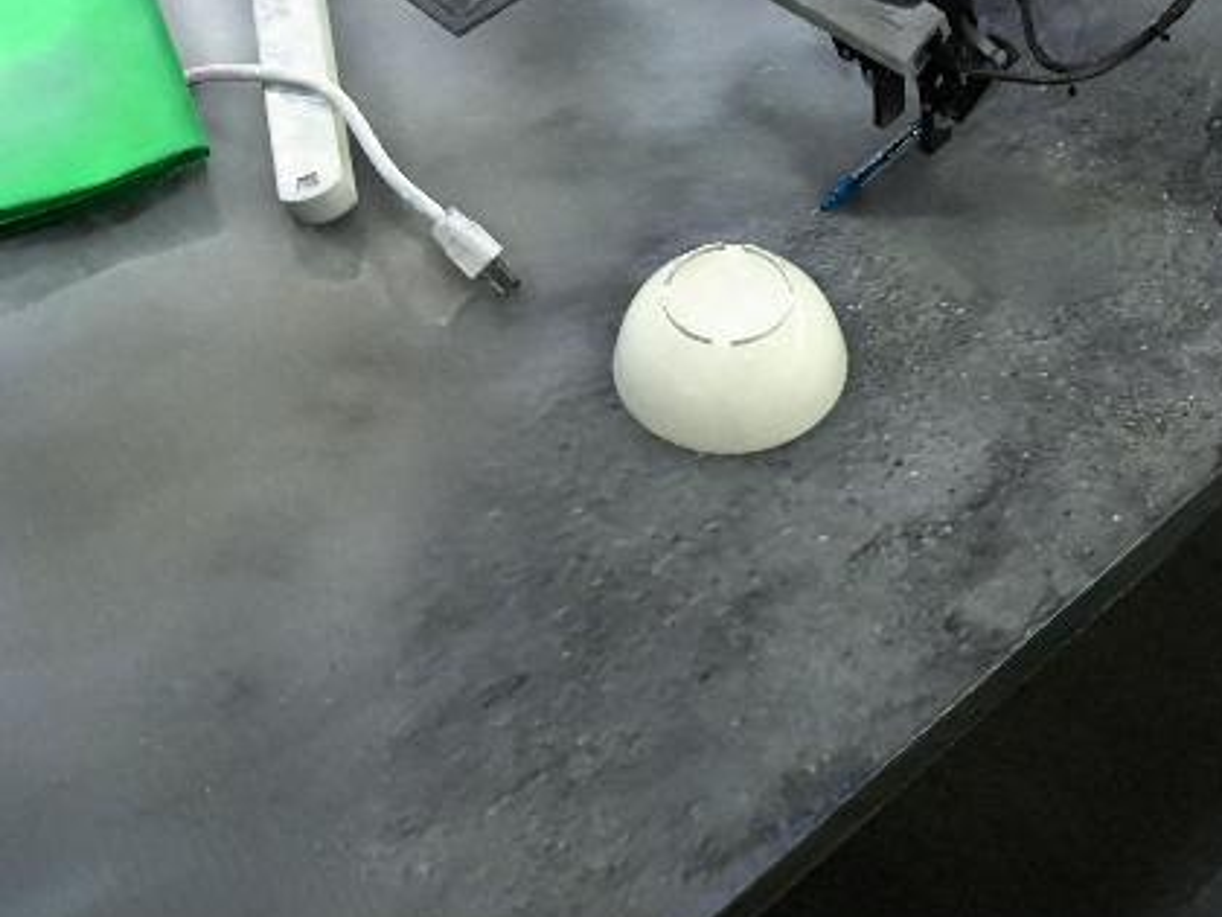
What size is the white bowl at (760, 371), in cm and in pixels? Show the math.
Physical size ≈ 12.9 cm
Edges: (614, 349), (846, 349)
Size in pixels = 846 - 614 = 232 px
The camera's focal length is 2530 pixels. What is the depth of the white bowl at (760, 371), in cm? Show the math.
Depth = focal length × physical size / size in pixels = 2530 × 12.9 / 232 = 140.7 cm
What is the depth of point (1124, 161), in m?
1.548
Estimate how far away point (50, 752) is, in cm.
125.6
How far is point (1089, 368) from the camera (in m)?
1.442
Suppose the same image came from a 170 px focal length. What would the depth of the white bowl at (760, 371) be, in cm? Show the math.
Depth = focal length × physical size / size in pixels = 170 × 12.9 / 232 = 9.5 cm
